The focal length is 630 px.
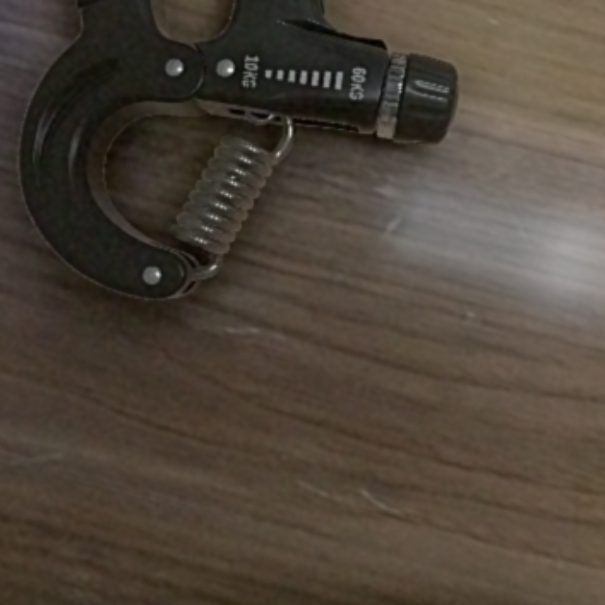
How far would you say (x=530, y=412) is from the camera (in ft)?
0.509

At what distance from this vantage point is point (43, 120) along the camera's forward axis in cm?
14.8

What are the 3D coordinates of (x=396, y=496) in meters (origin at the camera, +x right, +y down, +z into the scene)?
(0.024, 0.046, 0.159)

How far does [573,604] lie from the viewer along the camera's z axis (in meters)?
0.155

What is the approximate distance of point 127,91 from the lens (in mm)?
145

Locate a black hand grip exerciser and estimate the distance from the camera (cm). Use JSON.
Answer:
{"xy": [129, 71], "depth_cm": 14.5}

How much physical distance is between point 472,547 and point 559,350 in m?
0.052

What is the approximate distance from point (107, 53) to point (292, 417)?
0.321 ft

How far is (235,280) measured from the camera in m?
0.162

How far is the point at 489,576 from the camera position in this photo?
0.516ft

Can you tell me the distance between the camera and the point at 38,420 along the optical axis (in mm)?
168

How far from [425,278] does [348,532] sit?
64 mm

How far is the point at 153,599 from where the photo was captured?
0.166 metres

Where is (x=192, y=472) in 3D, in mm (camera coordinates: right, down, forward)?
(-26, 40, 164)
